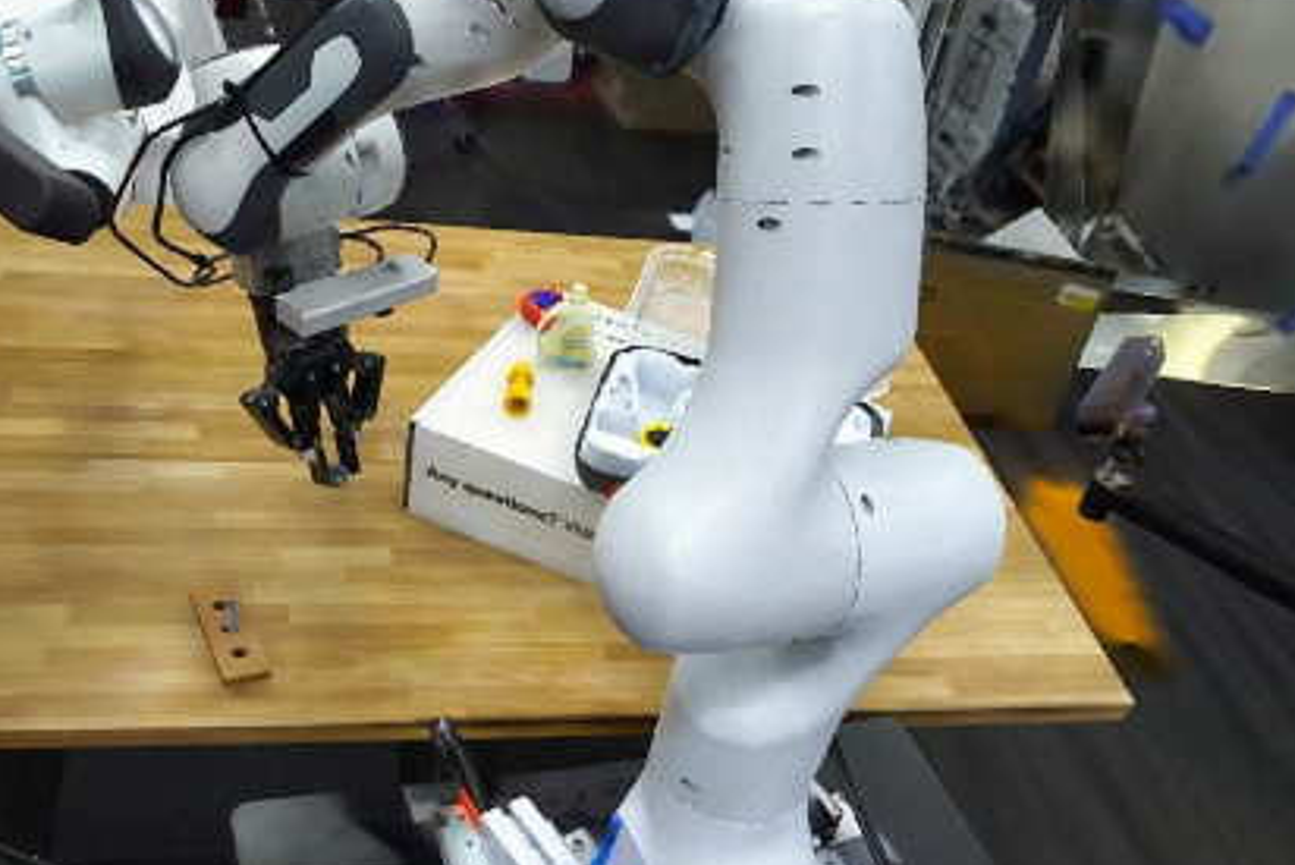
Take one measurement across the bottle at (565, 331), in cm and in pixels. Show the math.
True size ~ 7.8 cm
Endpoints: (565, 298), (565, 371)
Apparent size = 371 - 298 = 73 px
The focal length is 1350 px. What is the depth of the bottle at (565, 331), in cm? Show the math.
Depth = focal length * true size / apparent size = 1350 * 7.8 / 73 = 144.2 cm
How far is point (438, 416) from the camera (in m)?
1.309
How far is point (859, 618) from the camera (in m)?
0.759
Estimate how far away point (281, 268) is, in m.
1.068
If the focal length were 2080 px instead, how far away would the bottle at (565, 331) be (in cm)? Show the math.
Depth = focal length * true size / apparent size = 2080 * 7.8 / 73 = 222.2 cm
